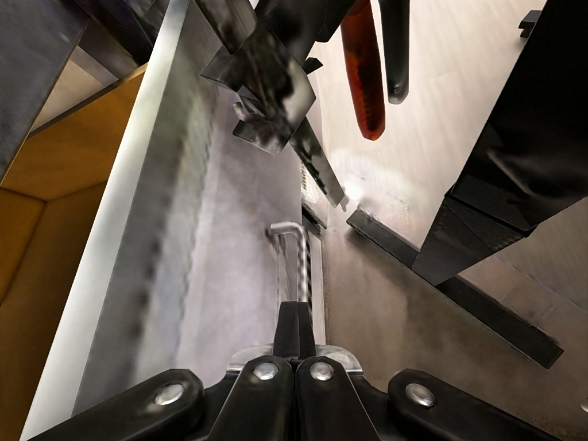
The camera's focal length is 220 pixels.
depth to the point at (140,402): 40 mm
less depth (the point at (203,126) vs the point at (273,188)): The point at (203,126)
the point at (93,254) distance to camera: 71 mm
